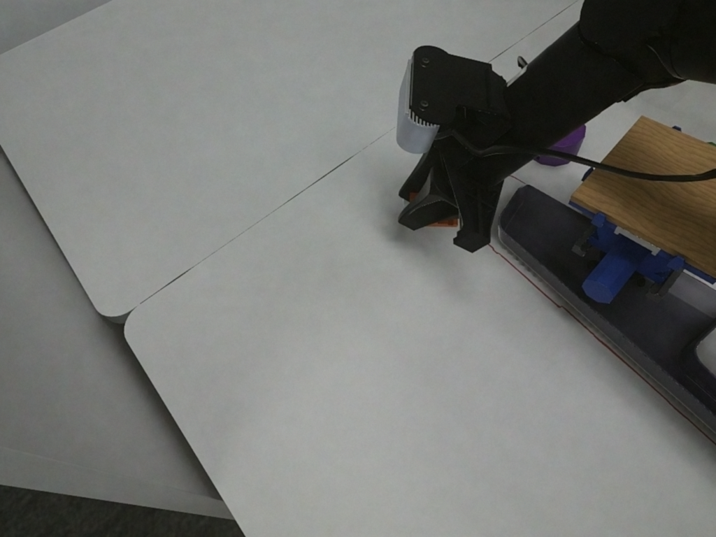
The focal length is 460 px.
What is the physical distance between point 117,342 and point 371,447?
0.946 ft

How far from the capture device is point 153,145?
0.620 m

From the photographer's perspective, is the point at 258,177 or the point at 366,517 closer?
the point at 366,517

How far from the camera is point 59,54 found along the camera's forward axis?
75.3cm

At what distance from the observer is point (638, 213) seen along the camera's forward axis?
34.0cm

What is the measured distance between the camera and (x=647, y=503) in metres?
0.356

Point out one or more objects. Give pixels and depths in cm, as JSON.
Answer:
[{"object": "blue mechanical apparatus", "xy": [628, 262], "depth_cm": 36.4}]

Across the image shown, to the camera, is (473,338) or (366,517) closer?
(366,517)

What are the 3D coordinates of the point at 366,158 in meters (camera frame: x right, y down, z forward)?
(0.010, -0.135, 0.569)

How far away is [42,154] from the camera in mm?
633

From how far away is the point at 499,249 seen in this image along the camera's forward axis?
48.4 centimetres

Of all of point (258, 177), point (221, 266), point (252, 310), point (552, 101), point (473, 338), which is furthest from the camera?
point (258, 177)

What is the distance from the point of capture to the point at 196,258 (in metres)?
0.517

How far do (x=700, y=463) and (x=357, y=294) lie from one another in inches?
12.52

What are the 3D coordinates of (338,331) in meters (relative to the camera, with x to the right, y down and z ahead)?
(-0.020, 0.061, 0.455)

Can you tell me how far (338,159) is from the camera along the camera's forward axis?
0.573 m

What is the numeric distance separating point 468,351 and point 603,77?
0.817 feet

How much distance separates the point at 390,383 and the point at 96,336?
276mm
